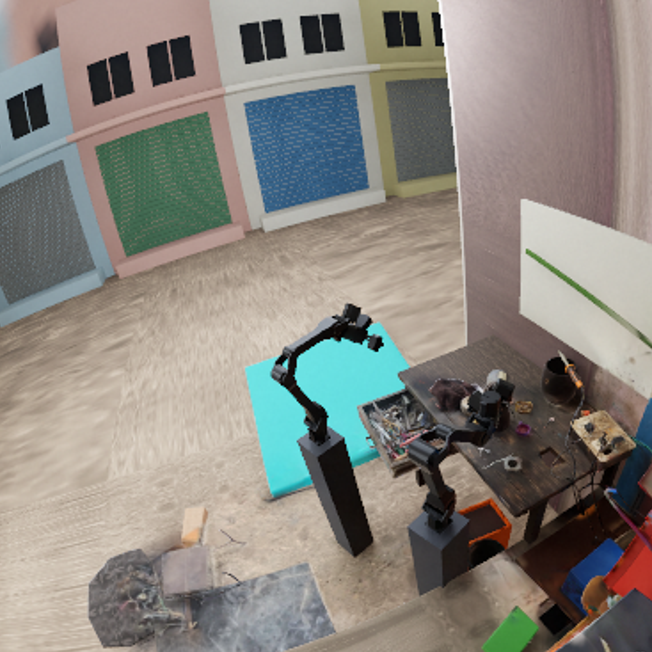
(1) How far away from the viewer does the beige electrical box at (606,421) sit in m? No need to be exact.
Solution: 1.23
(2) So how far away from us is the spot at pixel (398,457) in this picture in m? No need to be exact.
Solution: 1.51
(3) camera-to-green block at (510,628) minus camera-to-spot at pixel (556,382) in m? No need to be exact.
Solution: -0.41
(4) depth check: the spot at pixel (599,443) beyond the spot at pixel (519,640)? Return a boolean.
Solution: true
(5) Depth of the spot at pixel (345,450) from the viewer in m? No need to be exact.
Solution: 1.62
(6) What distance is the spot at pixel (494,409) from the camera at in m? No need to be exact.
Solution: 1.10
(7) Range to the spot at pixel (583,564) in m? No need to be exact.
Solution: 0.97
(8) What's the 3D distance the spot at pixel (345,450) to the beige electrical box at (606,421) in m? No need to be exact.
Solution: 1.02
